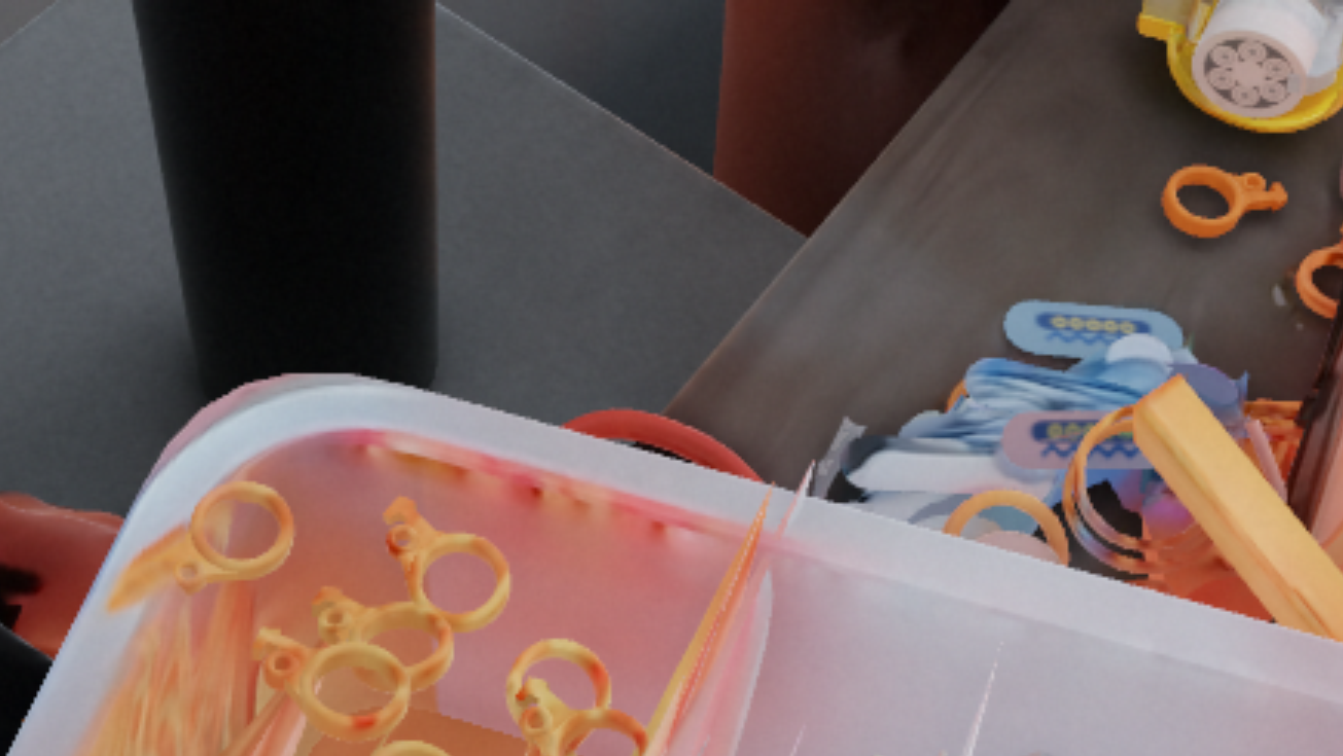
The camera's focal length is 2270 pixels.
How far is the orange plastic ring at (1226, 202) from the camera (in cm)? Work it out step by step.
Physical size: about 3.8 cm
Endpoints: (1164, 202), (1287, 202)
Size in pixels = 1287 - 1164 = 123 px
Depth = focal length * physical size / size in pixels = 2270 * 3.8 / 123 = 70.1 cm
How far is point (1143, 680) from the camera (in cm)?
51.8
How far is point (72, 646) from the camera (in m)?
0.504
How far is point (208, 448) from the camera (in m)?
0.535
